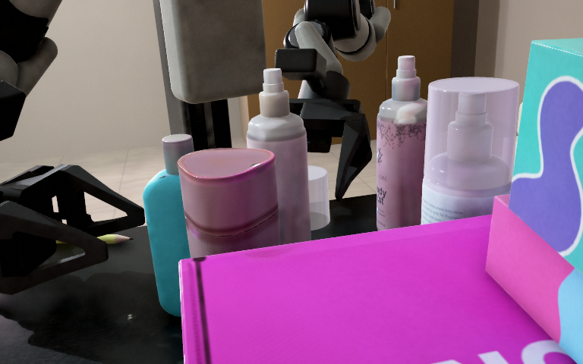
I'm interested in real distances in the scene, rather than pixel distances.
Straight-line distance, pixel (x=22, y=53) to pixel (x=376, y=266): 631 mm.
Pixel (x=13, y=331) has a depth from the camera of 396 mm.
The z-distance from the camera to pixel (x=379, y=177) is 495 mm.
